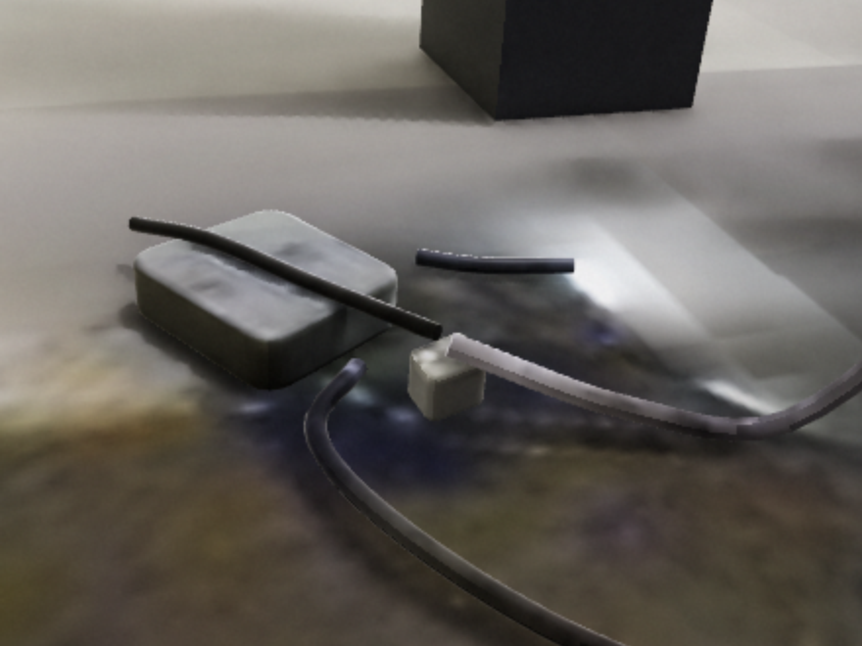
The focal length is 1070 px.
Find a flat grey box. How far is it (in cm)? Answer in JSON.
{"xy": [243, 284], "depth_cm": 41.7}
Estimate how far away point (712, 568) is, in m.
0.345
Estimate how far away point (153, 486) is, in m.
0.353
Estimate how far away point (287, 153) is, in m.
0.587
